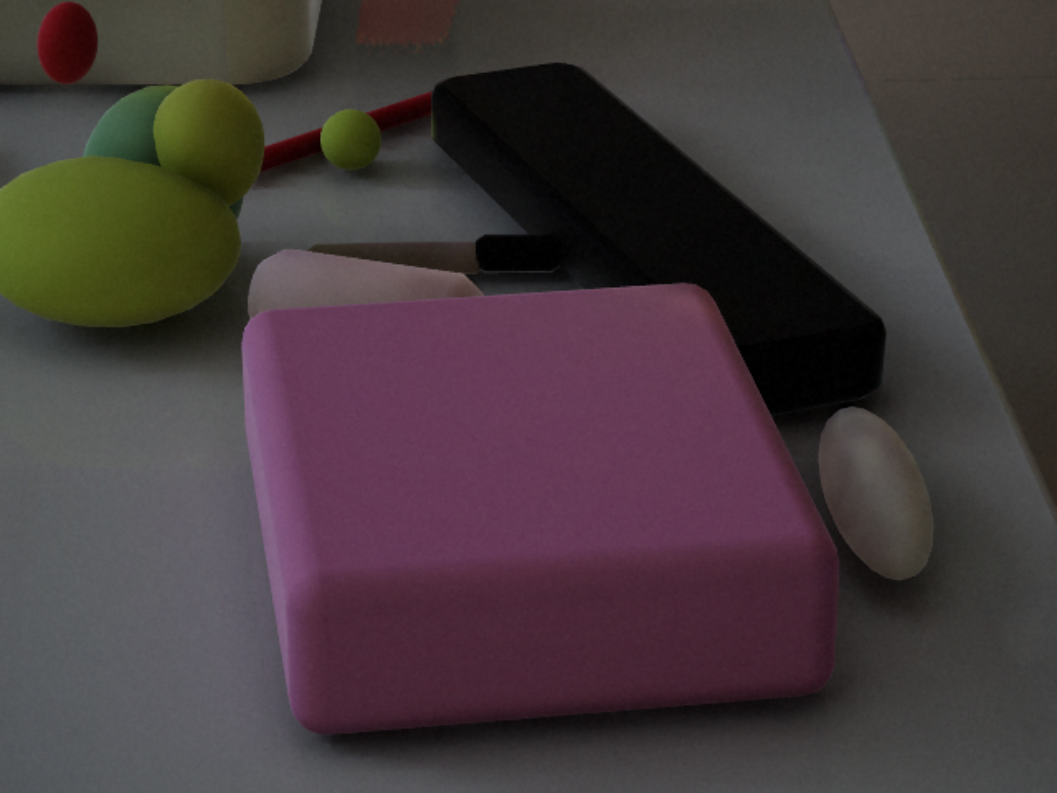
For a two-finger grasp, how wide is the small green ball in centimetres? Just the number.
1.4
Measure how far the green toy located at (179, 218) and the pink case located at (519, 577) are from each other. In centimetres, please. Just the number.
16.5
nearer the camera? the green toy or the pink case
pink case
